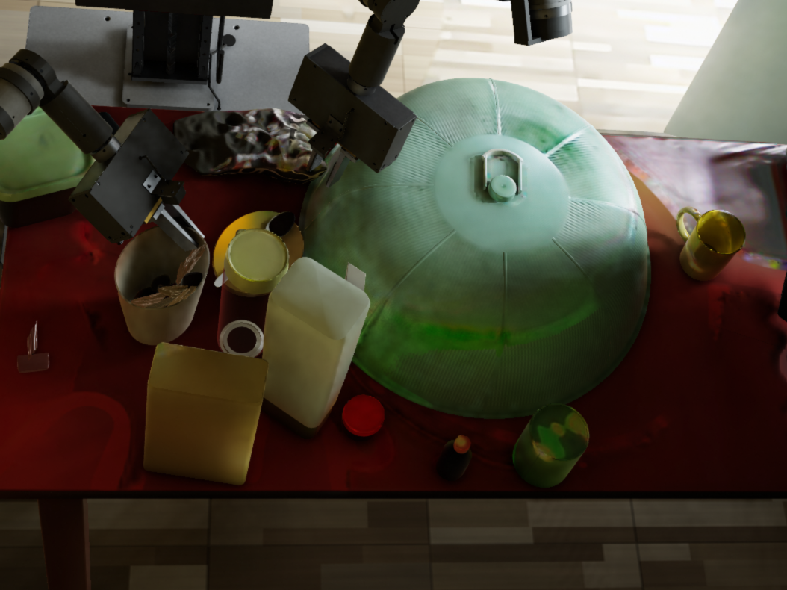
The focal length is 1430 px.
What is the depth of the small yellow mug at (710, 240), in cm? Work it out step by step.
Physical span ~ 10.9 cm
Edges: (710, 210), (710, 279)
Span in the image = 279 - 210 = 69 px
Distance = focal length * physical span / span in the image = 1430 * 10.9 / 69 = 225.9 cm
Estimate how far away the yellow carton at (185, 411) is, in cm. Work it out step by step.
Physical span ~ 13.1 cm
Edges: (146, 405), (257, 423)
Span in the image = sqrt((257 - 146)**2 + (423 - 405)**2) = 112 px
Distance = focal length * physical span / span in the image = 1430 * 13.1 / 112 = 167.3 cm
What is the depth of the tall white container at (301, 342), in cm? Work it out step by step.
Physical span ~ 11.7 cm
Edges: (264, 329), (351, 359)
Span in the image = sqrt((351 - 264)**2 + (359 - 329)**2) = 92 px
Distance = focal length * physical span / span in the image = 1430 * 11.7 / 92 = 181.9 cm
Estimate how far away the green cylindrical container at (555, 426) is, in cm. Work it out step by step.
Physical span ~ 8.0 cm
Edges: (525, 428), (576, 462)
Span in the image = sqrt((576 - 525)**2 + (462 - 428)**2) = 61 px
Distance = focal length * physical span / span in the image = 1430 * 8.0 / 61 = 187.5 cm
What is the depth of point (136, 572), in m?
2.561
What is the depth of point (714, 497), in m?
2.016
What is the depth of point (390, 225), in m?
1.947
